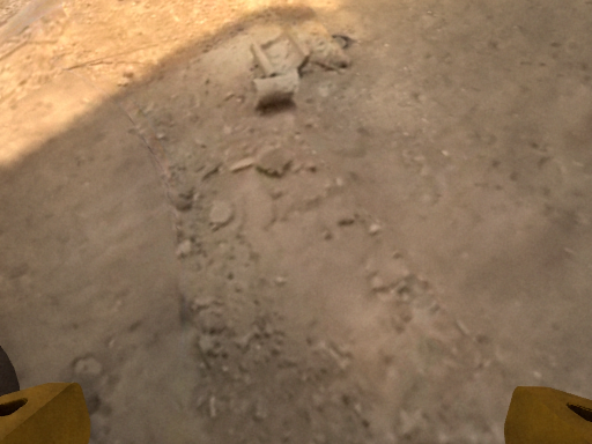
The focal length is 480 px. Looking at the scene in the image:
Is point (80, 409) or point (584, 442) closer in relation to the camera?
point (584, 442)

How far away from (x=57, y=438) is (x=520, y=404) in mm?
82

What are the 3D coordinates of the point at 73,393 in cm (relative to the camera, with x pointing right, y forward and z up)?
(-4.1, 8.8, -3.1)

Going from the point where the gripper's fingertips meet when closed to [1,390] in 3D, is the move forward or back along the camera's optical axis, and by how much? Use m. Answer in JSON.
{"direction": "forward", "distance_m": 0.118}

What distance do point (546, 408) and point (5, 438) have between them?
84 mm

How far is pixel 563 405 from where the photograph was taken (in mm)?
79

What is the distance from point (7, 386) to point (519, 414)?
217 millimetres

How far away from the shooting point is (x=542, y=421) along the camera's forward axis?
0.263ft

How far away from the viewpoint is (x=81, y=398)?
0.091 m

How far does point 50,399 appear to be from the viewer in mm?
81

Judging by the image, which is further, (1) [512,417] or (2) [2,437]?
(1) [512,417]

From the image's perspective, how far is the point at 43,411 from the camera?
79 mm

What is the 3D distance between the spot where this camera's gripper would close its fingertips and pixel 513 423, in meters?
0.041

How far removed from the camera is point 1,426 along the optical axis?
72 mm

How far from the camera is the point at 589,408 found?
0.079m

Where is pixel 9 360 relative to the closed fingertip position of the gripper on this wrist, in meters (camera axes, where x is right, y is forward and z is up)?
(-0.140, 0.142, -0.032)

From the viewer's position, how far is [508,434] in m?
0.093

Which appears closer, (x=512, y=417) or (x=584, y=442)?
(x=584, y=442)

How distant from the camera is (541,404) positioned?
0.081 metres

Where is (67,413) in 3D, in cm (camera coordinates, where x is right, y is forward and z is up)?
(-4.1, 8.6, -3.4)

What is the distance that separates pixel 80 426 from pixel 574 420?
0.282 feet

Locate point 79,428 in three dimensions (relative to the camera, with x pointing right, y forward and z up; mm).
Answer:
(-41, 91, -39)

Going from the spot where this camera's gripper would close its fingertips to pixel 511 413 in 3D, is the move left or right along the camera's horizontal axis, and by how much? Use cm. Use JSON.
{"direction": "right", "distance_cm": 4.1}

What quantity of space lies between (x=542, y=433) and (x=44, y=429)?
0.271 ft
